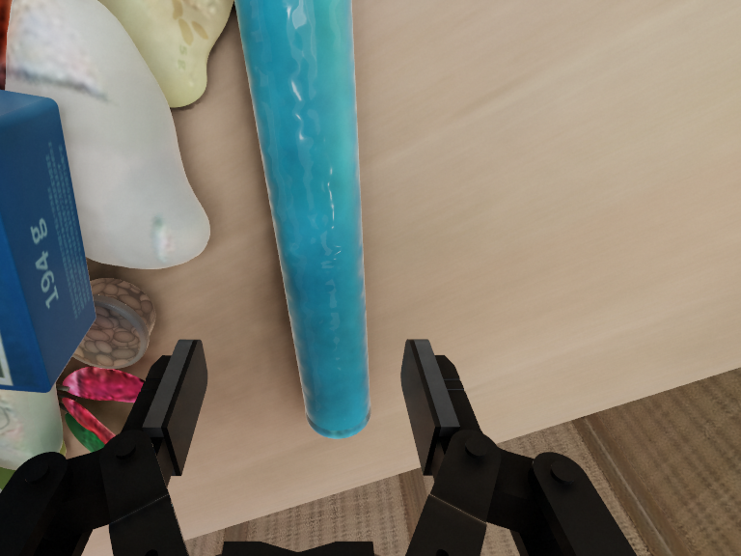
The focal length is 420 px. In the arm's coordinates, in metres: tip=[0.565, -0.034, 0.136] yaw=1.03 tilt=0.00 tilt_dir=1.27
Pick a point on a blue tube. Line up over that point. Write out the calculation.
Blue tube: at (289, 100)
Going straight down, the gripper lands at: (306, 260)
Error right in the picture ≈ -0.006 m
Error up in the picture ≈ 0.072 m
Picture right, in the arm's axes = (cos(yaw), sin(yaw)) = (cos(1.03), sin(1.03)) = (0.515, 0.857)
Picture up, in the arm's axes = (-sin(yaw), cos(yaw)) = (-0.857, 0.515)
Move = error right × picture right + error up × picture up = -0.006 × (0.515, 0.857) + 0.072 × (-0.857, 0.515) = (-0.065, 0.032) m
Target = tip + move = (0.565, -0.034) + (-0.065, 0.032) = (0.500, -0.002) m
Distance to move = √((-0.065)² + 0.032²) = 0.072 m
Lined up already (within 0.02 m)? 0.072 ≥ 0.02, so no
